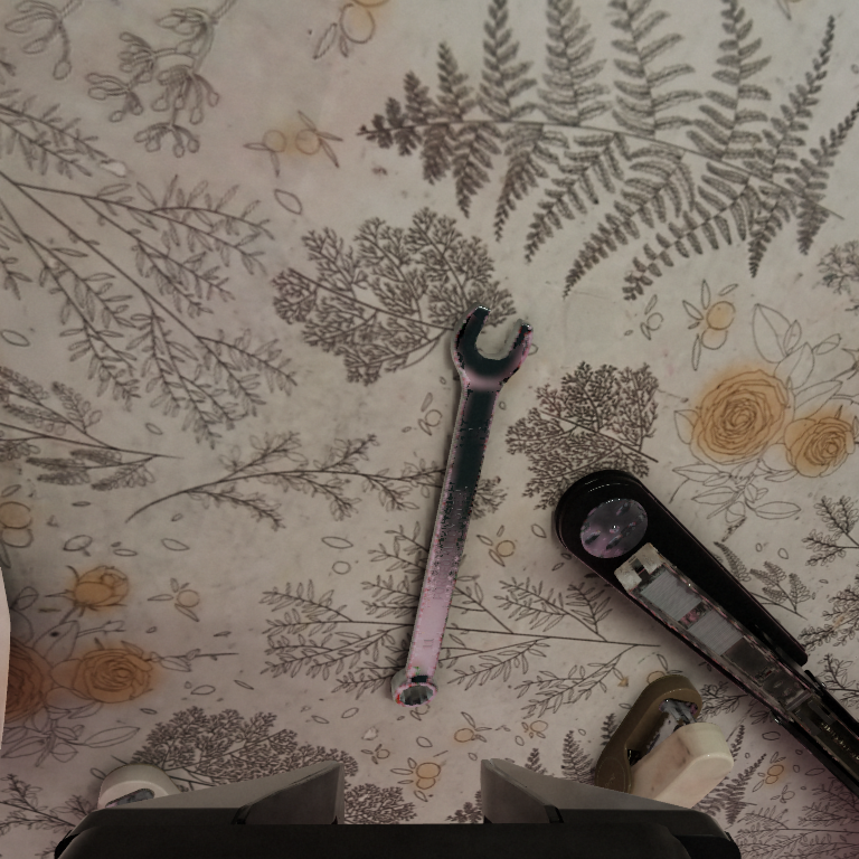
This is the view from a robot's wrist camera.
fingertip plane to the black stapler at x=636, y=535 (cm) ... 14.2
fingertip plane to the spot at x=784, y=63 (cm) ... 9.0
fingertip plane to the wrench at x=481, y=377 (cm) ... 10.6
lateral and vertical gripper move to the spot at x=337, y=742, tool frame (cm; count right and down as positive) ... -3.5, 6.4
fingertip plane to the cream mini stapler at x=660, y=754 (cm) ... 17.3
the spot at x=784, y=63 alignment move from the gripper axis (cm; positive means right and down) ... 11.2, -18.3
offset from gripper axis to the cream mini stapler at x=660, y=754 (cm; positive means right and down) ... 10.1, 7.2
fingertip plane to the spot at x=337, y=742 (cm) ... 16.8
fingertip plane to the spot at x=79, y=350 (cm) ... 8.3
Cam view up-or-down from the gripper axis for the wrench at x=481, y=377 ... up
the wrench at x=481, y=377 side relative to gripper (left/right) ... right
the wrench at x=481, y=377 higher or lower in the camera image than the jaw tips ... higher
